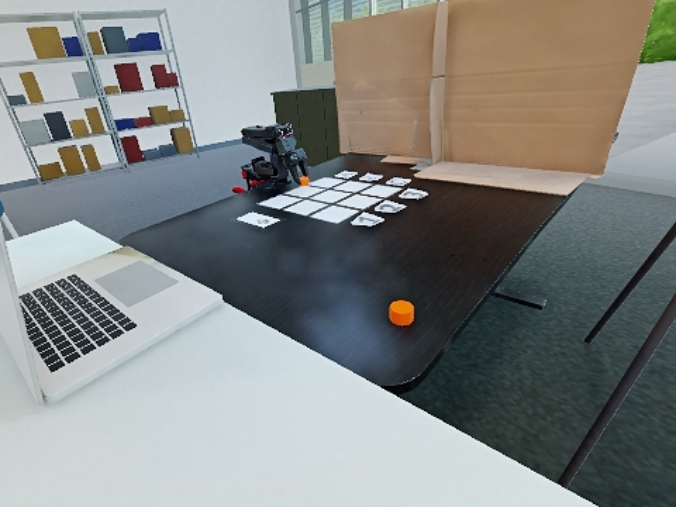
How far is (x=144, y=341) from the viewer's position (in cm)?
45.7

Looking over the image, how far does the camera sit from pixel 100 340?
1.514 ft

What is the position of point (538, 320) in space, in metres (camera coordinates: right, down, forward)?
(0.845, 0.286, 1.649)

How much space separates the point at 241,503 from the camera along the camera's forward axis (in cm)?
29.0

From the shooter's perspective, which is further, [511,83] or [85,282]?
[511,83]

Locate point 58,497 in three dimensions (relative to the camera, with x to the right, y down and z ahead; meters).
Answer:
(-0.244, 0.213, 0.294)

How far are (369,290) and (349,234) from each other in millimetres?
224

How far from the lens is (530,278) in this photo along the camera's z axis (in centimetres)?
195.0

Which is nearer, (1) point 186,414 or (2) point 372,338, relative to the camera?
(1) point 186,414

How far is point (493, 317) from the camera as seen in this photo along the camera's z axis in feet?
5.507

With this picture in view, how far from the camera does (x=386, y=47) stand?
1.186m

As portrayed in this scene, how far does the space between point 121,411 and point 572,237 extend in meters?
2.554

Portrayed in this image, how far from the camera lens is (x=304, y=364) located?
429 millimetres

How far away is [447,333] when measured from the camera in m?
0.488

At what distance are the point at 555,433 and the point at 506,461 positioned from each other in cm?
105.7

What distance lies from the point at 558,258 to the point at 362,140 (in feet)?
4.532

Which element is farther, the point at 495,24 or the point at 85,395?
the point at 495,24
